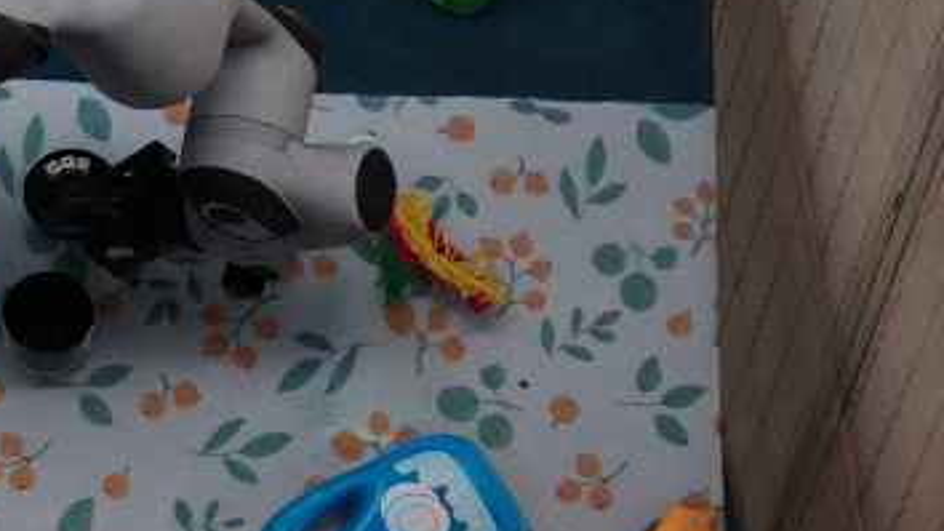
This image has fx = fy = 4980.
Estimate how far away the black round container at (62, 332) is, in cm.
428.3
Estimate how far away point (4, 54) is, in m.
3.671
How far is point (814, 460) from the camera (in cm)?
452.1
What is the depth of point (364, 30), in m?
4.381
